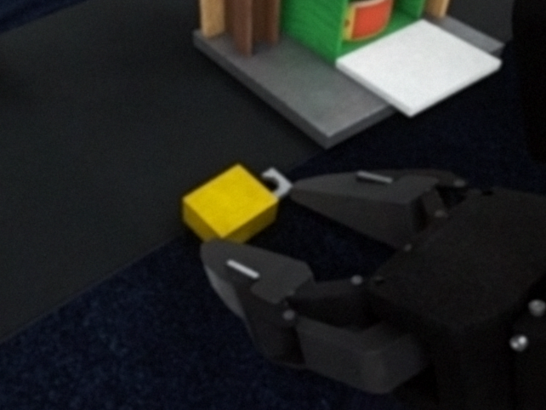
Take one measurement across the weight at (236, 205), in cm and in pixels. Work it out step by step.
Physical size ≈ 6.6 cm
Edges: (195, 231), (282, 177)
Size in the image = √((282 − 195)² + (231 − 177)²) = 102 px
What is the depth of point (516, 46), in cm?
13.4
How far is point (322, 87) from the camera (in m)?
0.422
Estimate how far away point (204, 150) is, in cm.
40.3
